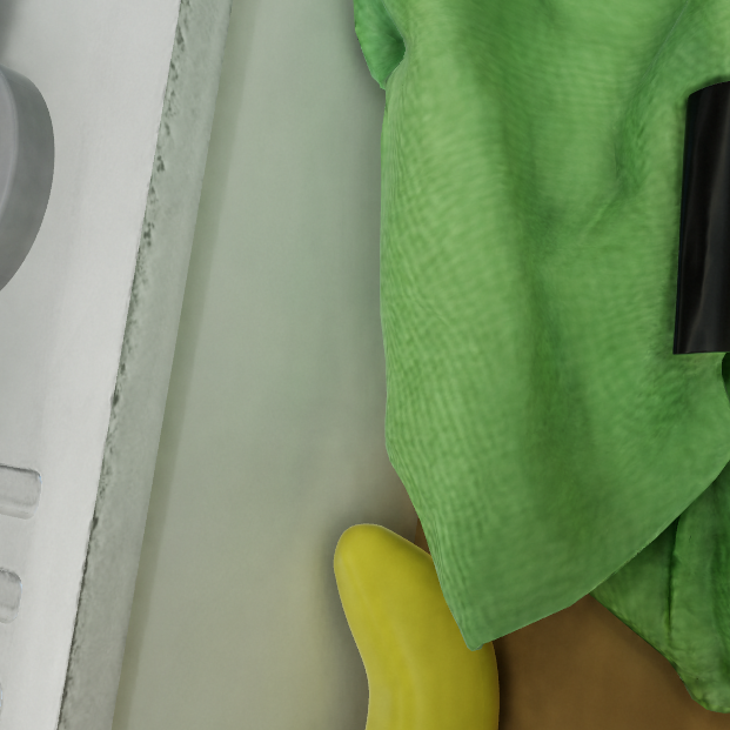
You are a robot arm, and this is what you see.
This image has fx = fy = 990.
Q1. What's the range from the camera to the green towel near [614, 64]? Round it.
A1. 0.21 m

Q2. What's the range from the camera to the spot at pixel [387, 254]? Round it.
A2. 0.19 m

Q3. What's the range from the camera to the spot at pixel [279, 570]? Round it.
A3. 0.21 m

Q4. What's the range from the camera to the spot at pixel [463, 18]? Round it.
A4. 0.19 m

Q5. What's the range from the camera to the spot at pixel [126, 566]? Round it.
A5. 0.17 m

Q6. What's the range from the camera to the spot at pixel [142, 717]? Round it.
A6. 0.18 m

